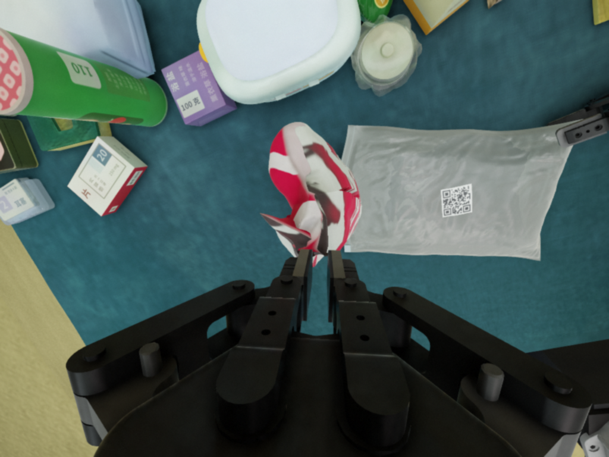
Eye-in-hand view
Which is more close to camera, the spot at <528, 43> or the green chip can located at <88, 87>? The green chip can located at <88, 87>.
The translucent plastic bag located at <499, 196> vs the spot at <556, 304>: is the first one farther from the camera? No.
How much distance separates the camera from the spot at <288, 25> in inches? 10.4 inches.
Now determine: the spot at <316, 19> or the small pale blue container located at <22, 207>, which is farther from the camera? The small pale blue container located at <22, 207>.
